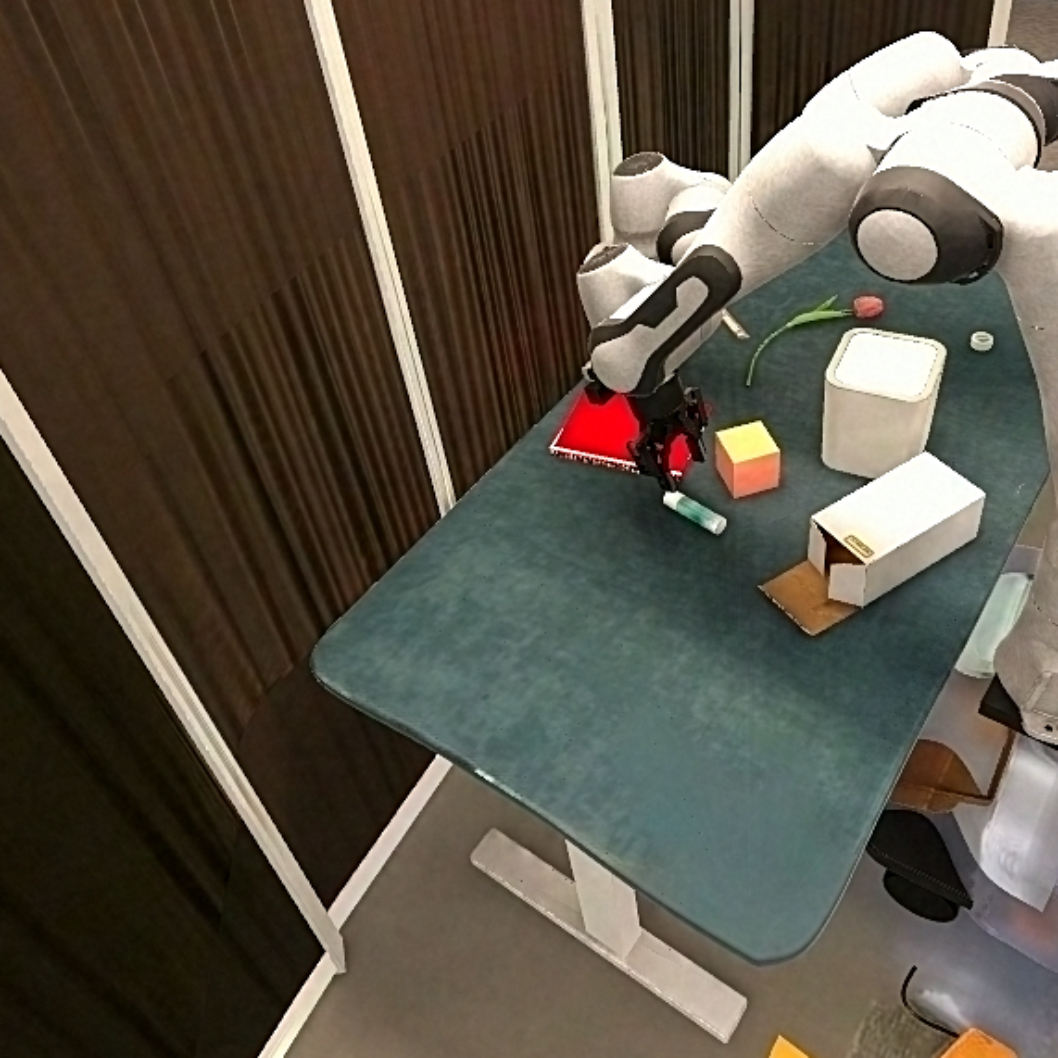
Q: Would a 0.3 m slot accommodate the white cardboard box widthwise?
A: yep
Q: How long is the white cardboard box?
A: about 0.29 m
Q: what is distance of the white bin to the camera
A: about 1.38 m
